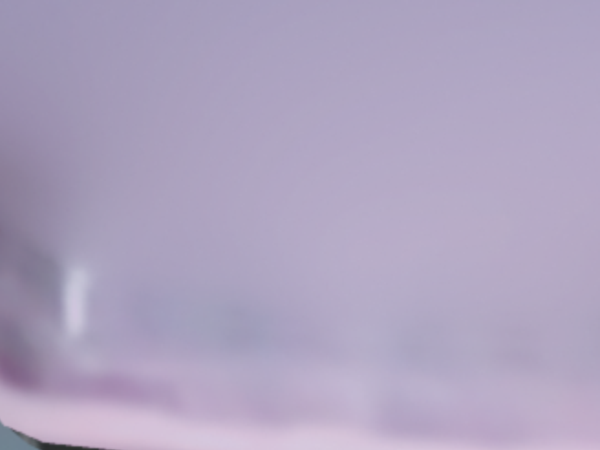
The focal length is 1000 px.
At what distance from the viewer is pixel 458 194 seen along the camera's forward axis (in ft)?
0.31

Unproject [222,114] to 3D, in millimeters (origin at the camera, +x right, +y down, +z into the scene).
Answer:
(-8, -12, 108)

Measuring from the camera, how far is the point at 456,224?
0.315 ft

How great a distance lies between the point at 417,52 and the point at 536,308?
27 millimetres

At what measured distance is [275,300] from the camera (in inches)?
4.16

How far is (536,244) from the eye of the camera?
3.63 inches

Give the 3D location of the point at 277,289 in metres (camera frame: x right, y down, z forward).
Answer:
(-0.002, 0.007, 0.106)

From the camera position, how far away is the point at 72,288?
11.8cm

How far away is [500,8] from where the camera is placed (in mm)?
94

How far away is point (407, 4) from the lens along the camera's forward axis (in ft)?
0.32

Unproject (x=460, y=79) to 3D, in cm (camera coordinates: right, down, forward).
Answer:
(1.5, -1.4, 9.6)

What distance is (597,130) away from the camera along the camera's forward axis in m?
0.09

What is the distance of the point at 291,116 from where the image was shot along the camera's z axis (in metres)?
0.10

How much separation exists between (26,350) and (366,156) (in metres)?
0.05
